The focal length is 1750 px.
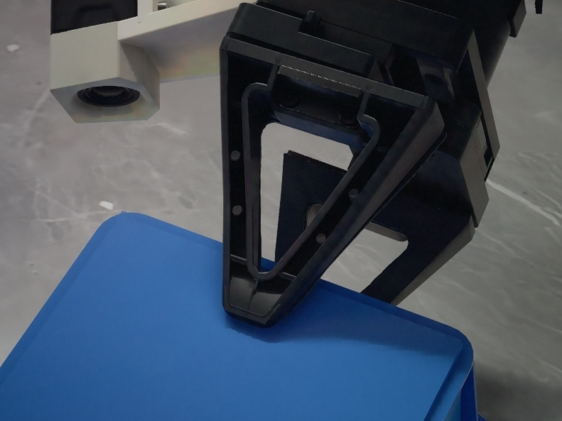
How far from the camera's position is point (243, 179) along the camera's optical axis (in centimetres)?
51.1

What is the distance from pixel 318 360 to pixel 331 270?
0.160 metres

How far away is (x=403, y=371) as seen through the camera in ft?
1.596

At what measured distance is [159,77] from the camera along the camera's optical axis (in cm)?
58.0

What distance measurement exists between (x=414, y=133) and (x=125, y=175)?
22.1cm

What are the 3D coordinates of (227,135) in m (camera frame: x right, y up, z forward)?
(-0.015, 0.022, 0.504)

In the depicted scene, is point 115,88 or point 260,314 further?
point 115,88

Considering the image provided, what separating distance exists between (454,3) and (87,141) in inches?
8.44

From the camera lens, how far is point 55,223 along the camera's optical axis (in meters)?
0.667

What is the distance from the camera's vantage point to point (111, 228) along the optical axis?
1.714ft

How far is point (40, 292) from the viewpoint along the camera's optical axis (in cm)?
64.2

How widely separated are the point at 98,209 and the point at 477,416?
0.701 feet

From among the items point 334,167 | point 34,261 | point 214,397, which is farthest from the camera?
point 34,261

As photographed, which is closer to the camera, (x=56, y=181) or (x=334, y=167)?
(x=334, y=167)

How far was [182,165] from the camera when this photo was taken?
68.8 cm

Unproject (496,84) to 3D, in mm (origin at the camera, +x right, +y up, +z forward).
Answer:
(88, 52, 719)

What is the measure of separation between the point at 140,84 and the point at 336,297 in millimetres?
104

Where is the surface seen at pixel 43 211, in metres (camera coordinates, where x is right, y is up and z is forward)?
(-0.091, -0.001, 0.672)

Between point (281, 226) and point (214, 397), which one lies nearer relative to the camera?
point (214, 397)

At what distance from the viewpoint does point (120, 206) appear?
0.673 m

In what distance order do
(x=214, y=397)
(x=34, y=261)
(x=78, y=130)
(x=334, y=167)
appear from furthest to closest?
(x=78, y=130), (x=34, y=261), (x=334, y=167), (x=214, y=397)

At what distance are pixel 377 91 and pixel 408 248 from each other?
95mm

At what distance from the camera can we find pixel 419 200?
57.8 cm
